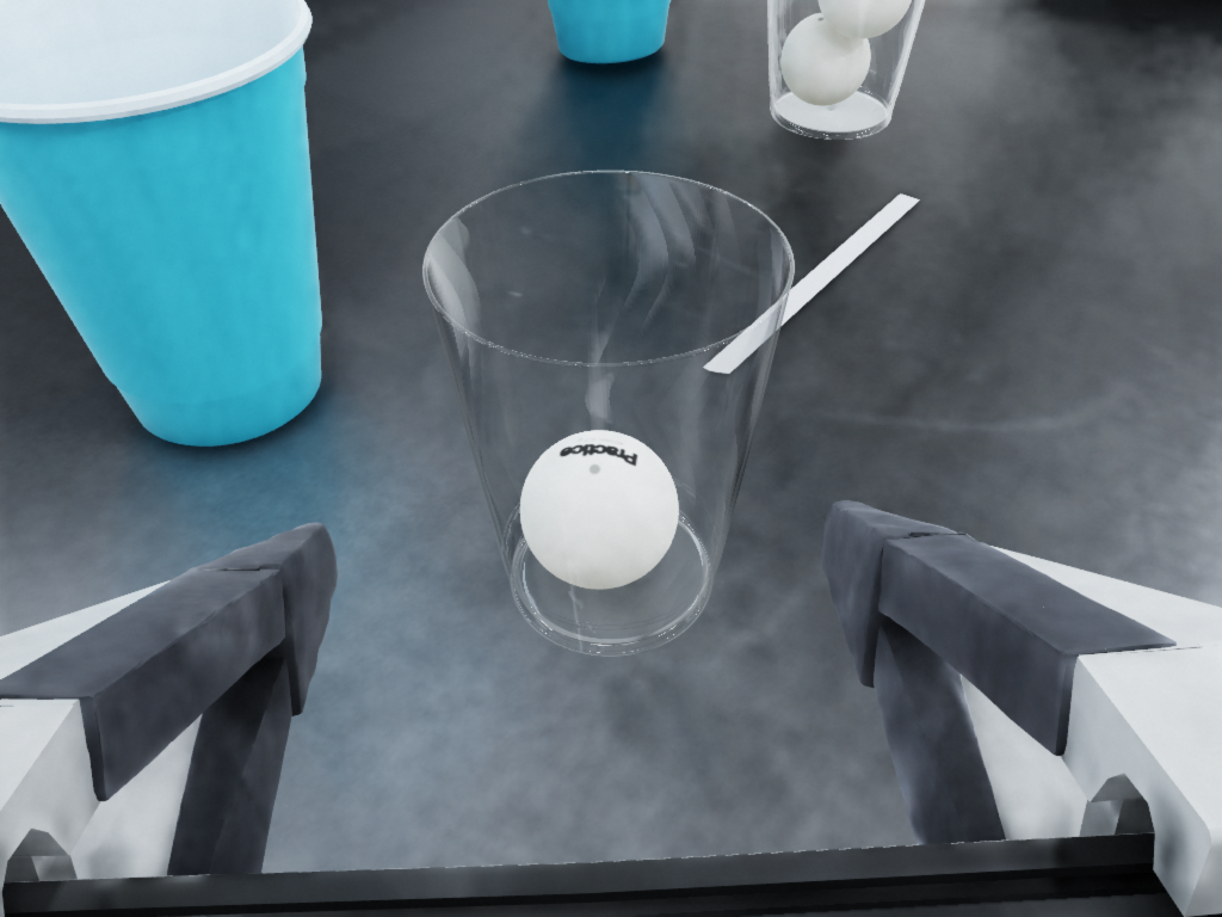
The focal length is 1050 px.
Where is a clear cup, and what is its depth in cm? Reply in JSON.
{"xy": [569, 370], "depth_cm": 18.8}
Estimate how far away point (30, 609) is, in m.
0.272
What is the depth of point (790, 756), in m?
0.239
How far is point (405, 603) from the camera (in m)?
0.273
